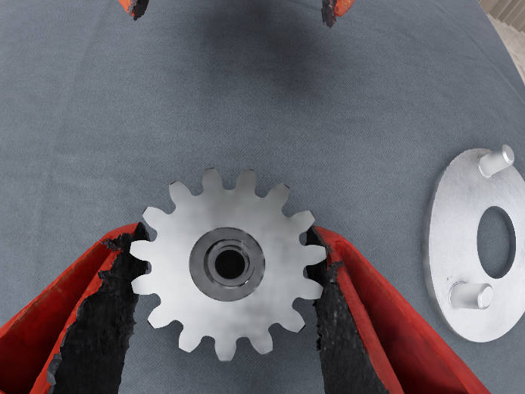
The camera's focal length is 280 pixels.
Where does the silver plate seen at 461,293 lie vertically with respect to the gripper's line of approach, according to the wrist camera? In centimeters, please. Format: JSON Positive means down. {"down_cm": 5.7}
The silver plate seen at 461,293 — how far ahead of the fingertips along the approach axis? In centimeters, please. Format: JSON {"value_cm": 1.6}
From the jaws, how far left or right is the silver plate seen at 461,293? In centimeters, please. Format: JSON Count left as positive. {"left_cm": -12.5}
